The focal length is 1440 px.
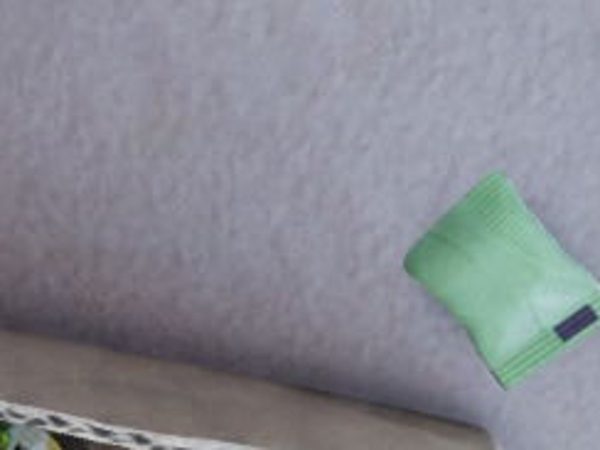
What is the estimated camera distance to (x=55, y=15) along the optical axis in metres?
0.26

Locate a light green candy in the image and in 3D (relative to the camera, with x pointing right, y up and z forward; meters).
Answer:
[485, 269], at (0.036, -0.009, 0.282)

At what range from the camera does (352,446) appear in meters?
0.25

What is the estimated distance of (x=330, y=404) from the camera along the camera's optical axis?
10.96 inches

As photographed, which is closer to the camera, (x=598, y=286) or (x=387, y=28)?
(x=387, y=28)

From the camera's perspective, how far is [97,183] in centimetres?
27.1

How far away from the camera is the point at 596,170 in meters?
0.28

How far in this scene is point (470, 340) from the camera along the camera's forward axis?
11.50 inches

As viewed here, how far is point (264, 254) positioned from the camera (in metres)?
0.28

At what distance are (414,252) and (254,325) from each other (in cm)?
3.5

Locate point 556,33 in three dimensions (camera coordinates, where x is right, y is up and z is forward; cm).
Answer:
(4.8, 3.6, 27.4)

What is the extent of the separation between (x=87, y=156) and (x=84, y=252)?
1.9cm

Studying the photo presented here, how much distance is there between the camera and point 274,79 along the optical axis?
270 millimetres

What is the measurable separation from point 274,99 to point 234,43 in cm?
1.3

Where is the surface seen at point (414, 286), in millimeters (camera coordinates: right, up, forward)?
(22, -12, 287)
